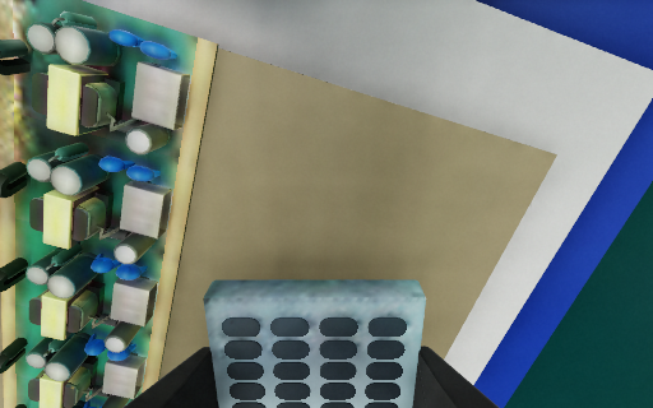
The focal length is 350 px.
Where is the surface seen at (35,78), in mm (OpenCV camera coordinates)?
(-64, -27, 77)

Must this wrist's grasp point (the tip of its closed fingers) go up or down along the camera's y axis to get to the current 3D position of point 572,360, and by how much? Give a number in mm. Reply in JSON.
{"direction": "down", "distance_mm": 44}

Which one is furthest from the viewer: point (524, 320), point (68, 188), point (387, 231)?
point (524, 320)

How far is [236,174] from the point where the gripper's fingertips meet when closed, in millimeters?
54

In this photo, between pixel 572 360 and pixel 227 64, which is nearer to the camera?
pixel 227 64

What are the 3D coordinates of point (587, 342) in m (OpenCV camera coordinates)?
(0.133, 0.071, 0.179)

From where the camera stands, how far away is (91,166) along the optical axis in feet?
0.288

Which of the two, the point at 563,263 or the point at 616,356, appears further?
the point at 616,356

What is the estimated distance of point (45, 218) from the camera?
0.087m

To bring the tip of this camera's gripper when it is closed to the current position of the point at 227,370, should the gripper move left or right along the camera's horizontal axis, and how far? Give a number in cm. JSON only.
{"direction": "left", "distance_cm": 1.9}

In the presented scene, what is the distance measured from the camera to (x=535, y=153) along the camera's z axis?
9.6cm

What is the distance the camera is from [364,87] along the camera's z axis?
0.093m

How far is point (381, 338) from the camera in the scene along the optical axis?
73 millimetres

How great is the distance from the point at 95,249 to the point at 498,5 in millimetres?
131

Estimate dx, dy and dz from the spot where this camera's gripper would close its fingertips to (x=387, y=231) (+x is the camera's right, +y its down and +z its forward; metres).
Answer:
(0.020, -0.029, 0.024)

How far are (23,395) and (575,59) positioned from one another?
0.203 metres

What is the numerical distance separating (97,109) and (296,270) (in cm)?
6.6

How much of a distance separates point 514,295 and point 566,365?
0.358ft

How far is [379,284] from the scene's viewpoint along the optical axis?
74mm

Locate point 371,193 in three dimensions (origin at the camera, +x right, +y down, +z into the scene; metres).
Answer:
(0.013, -0.003, 0.100)

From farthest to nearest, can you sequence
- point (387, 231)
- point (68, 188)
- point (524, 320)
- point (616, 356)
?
point (616, 356), point (524, 320), point (387, 231), point (68, 188)

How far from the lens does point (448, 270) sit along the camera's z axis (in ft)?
0.356

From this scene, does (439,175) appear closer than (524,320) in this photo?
Yes

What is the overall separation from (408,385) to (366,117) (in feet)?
0.212

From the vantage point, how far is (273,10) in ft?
0.284

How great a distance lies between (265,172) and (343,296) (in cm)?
4.4

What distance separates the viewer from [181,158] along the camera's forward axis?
0.095 meters
